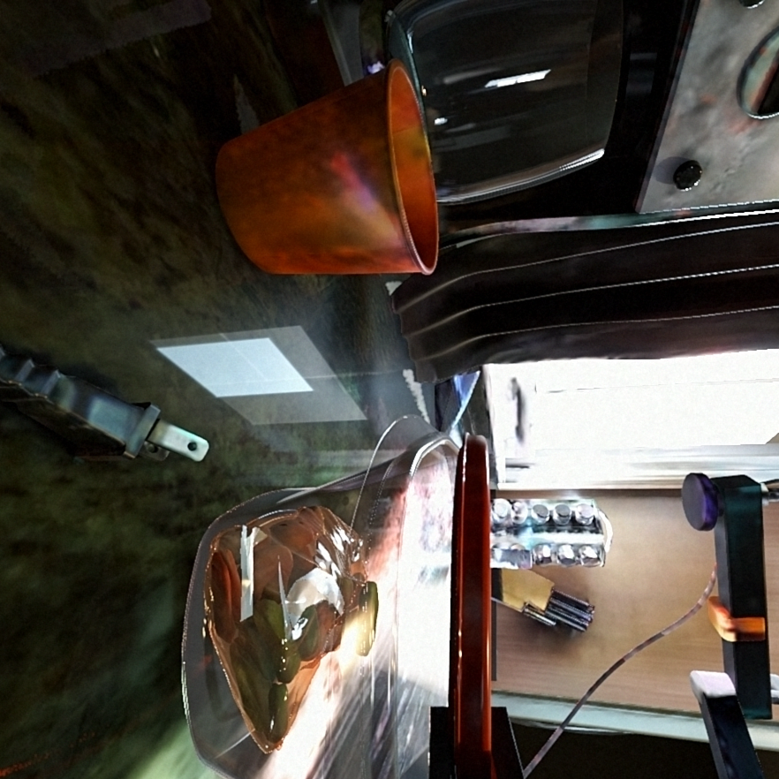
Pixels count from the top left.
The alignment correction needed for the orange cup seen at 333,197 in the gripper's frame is 49 mm left and 182 mm up.
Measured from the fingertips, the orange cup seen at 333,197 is 191 mm away.
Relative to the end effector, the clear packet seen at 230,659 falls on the left.
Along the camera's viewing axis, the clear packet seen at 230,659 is 127 mm out.
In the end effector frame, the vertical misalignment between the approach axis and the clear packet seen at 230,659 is 15 mm up.
